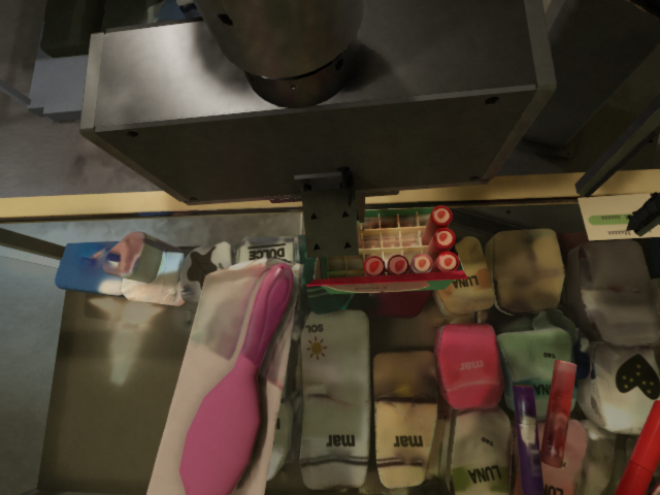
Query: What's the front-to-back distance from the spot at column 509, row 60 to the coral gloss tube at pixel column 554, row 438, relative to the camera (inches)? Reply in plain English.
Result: About 8.0 inches further away.
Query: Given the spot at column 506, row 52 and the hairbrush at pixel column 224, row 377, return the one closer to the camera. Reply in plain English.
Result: The spot at column 506, row 52 is closest.
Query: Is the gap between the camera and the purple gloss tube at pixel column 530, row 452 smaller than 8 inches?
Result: no
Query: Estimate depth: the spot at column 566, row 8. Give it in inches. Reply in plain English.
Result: Depth: 22.6 inches.
